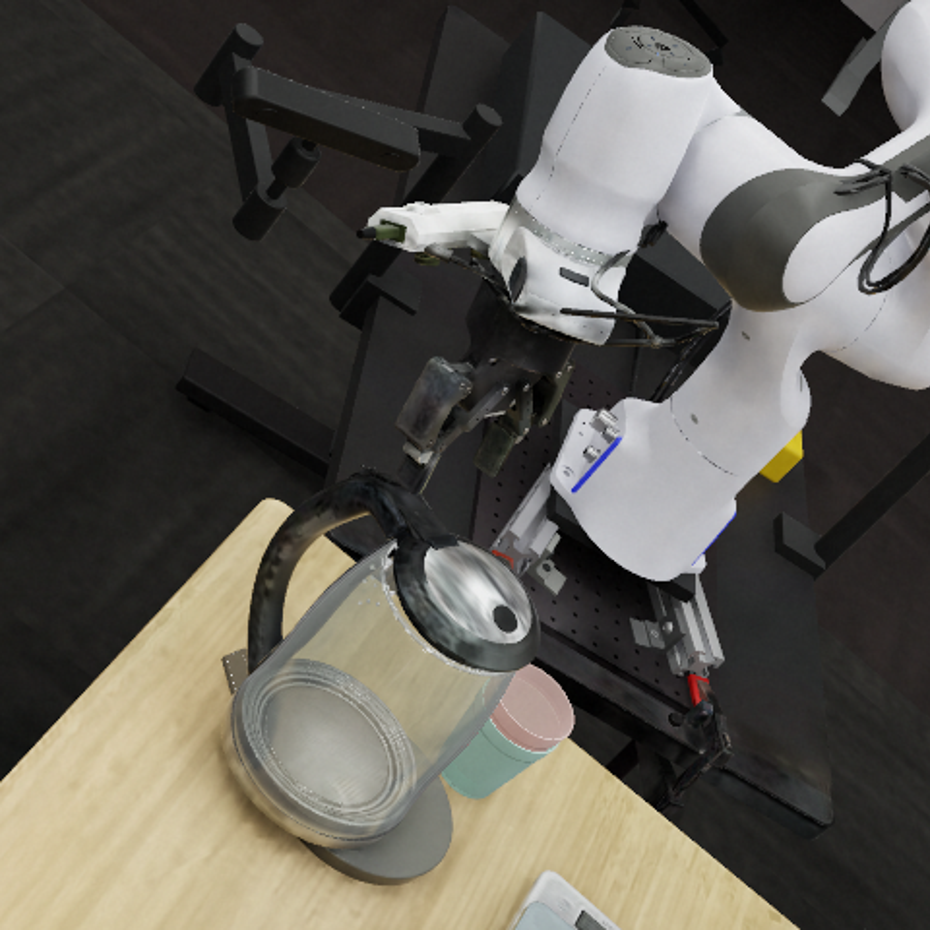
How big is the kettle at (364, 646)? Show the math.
Actual size ≈ 24.2 cm
Edges: (246, 794), (455, 535)
Size in the image = √((455 − 246)² + (794 − 535)²) = 333 px
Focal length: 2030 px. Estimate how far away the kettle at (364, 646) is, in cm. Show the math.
Depth = focal length × actual size ÷ size in the image = 2030 × 24.2 ÷ 333 = 147.5 cm
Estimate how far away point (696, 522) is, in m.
1.943
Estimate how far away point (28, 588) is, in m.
2.553
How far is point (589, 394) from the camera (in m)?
2.247
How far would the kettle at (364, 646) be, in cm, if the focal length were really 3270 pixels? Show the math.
Depth = focal length × actual size ÷ size in the image = 3270 × 24.2 ÷ 333 = 237.6 cm
